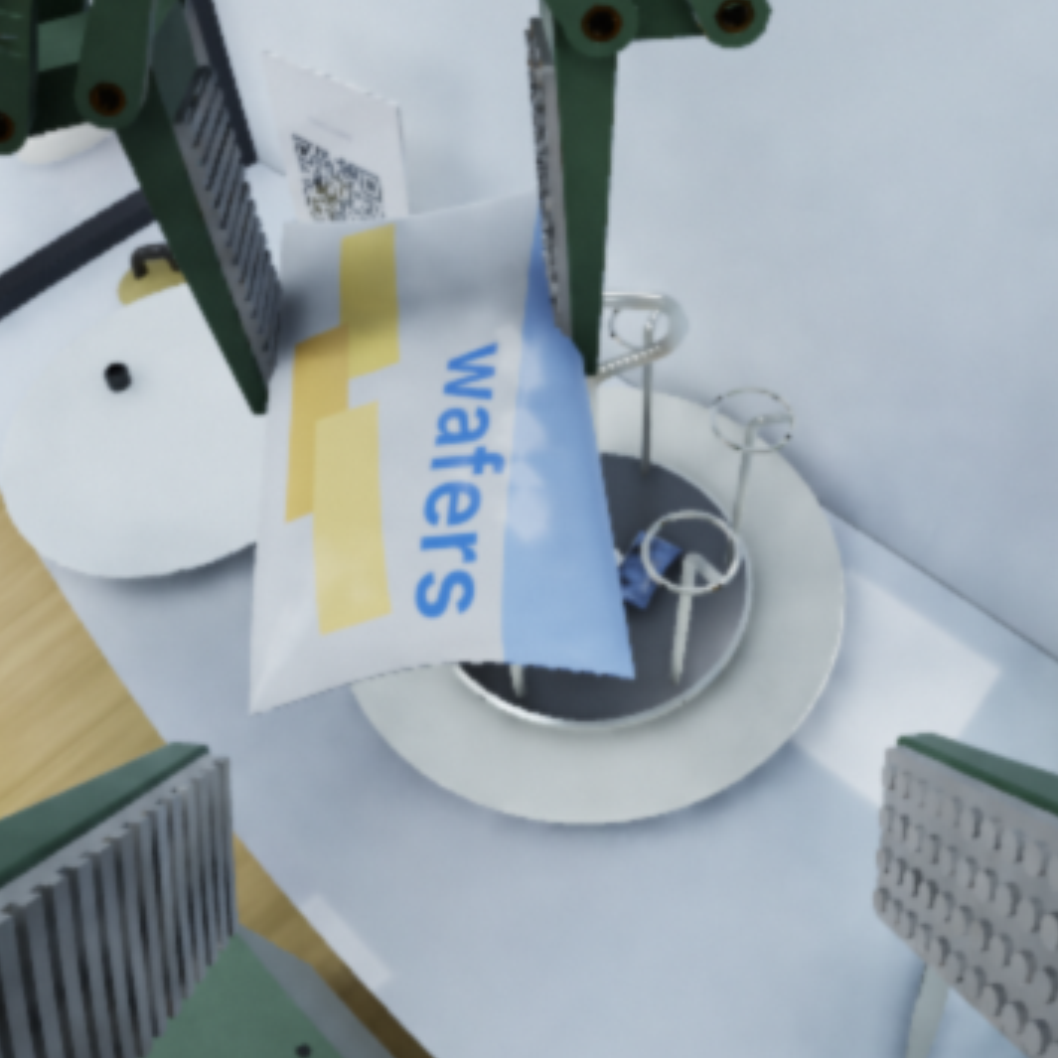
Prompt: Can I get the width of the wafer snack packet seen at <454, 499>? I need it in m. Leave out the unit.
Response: 0.060

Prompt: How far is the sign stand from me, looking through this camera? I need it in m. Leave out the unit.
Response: 0.583

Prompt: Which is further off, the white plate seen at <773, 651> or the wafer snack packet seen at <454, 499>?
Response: white plate

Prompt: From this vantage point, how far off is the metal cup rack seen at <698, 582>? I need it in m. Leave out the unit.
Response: 0.483

